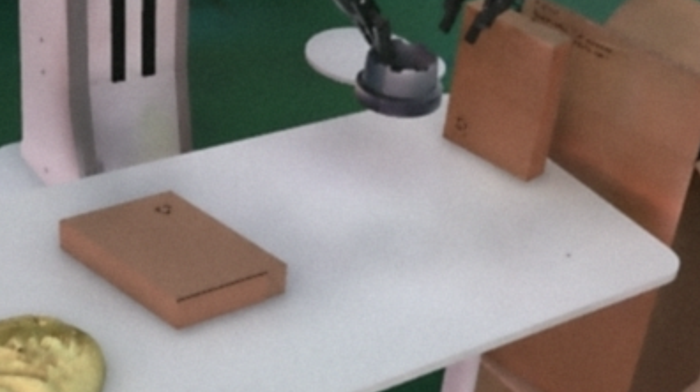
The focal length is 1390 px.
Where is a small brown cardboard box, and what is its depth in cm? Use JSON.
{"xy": [508, 89], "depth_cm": 216.9}
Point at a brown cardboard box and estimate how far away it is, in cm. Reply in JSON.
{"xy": [140, 237], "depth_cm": 187.0}
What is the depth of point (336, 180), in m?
2.15
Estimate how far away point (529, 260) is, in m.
2.05
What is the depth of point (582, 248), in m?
2.09
